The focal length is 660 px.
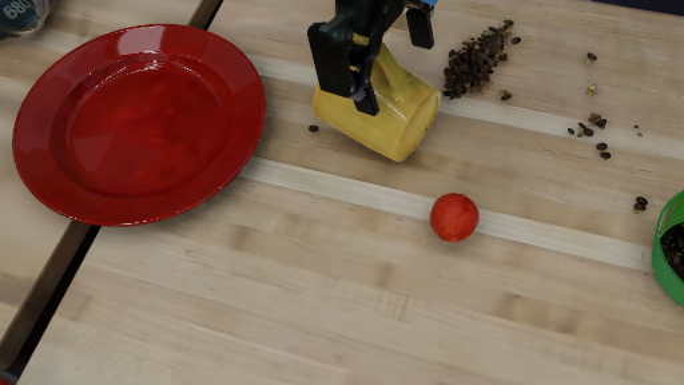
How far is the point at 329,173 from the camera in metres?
0.659

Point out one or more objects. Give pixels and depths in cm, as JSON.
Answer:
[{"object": "green bowl", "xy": [671, 278], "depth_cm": 54.6}, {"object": "red plate", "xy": [124, 120], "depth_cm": 69.6}, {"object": "red toy", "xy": [460, 213], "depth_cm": 58.0}]

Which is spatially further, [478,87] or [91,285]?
[478,87]

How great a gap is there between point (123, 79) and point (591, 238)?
51.7 cm

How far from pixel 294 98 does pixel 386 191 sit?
15.4cm

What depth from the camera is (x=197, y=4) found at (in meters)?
0.790

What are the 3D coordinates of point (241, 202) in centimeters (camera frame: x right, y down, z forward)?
(-9.9, 1.0, 64.5)

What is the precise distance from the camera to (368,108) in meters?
0.558

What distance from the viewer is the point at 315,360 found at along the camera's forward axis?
561 mm

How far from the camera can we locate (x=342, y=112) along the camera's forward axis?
24.60 inches

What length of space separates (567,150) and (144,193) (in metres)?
0.425

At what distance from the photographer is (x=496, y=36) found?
74.0 cm

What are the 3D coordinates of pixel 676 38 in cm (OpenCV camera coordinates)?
(37.5, -17.3, 73.5)

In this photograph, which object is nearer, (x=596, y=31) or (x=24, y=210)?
(x=24, y=210)

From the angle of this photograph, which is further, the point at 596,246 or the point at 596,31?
the point at 596,31

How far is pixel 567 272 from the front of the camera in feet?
1.949

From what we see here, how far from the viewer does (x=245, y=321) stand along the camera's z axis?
1.907ft

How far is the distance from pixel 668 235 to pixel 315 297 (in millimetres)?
325
